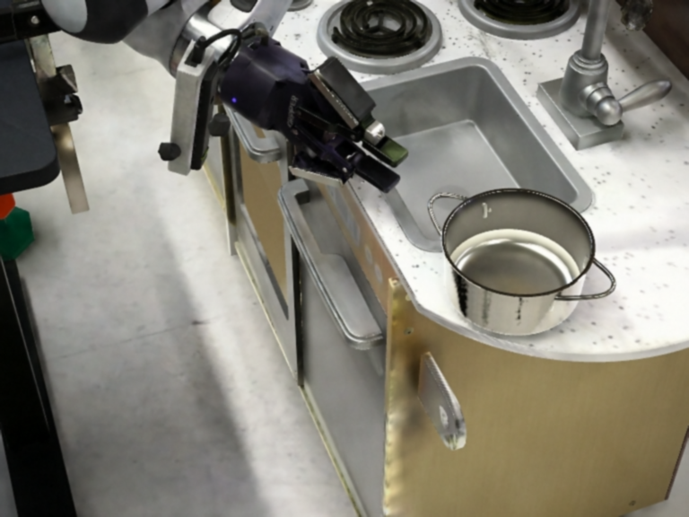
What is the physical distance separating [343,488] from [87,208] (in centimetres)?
56.6

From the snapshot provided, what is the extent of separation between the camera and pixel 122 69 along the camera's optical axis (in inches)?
88.64

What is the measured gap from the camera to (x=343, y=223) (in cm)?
128.4

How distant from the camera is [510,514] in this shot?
59.07 inches

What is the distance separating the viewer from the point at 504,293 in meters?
1.022

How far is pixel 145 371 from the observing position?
177.4 centimetres

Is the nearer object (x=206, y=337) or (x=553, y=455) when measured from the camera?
(x=553, y=455)

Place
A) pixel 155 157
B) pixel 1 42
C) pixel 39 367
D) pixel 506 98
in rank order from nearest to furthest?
pixel 1 42 < pixel 506 98 < pixel 39 367 < pixel 155 157

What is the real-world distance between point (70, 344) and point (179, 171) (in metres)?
0.732

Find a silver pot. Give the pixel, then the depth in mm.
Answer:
[509,286], 1110 mm

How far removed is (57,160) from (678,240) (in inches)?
21.80

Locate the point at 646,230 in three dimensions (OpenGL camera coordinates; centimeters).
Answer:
(27.6, 2.6, -116.1)

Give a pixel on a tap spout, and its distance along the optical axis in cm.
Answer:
(594,53), 120.7 cm

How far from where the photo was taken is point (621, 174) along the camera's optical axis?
1214 millimetres

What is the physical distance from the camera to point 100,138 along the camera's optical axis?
2.121 meters

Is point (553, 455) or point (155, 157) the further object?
point (155, 157)

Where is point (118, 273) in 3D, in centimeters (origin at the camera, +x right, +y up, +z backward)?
(-33.9, -2.2, -190.5)

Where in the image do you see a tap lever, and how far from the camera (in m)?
[652, 89], 1.210 m

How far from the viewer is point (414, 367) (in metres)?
1.226

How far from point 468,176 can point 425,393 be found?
0.236 metres
